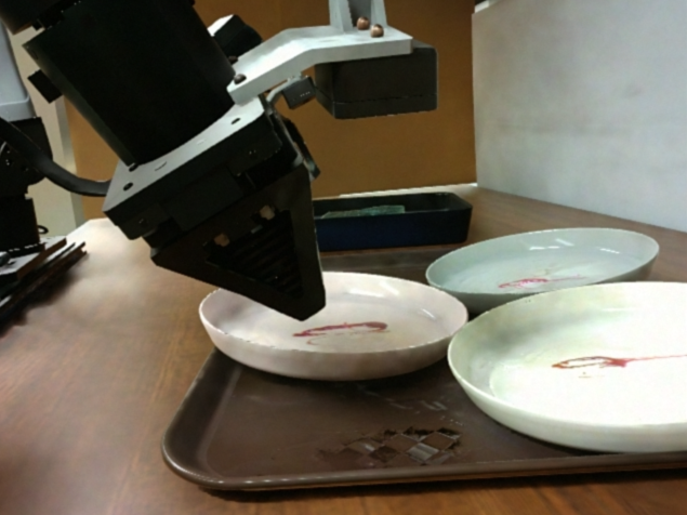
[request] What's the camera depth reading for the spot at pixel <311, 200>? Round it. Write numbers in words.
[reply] twenty-three centimetres
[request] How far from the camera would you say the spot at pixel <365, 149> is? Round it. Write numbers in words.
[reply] one hundred twenty-five centimetres
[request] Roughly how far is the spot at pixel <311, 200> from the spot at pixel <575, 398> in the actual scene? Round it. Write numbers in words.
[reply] eighteen centimetres
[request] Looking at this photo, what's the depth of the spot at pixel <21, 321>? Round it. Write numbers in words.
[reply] fifty-four centimetres
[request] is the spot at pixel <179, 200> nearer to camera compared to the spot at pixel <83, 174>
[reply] yes
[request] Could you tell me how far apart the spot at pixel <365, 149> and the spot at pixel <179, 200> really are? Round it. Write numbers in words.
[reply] one hundred seven centimetres
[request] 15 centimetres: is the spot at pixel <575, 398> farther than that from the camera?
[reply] yes
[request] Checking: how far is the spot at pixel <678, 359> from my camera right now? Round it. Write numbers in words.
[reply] thirty-two centimetres
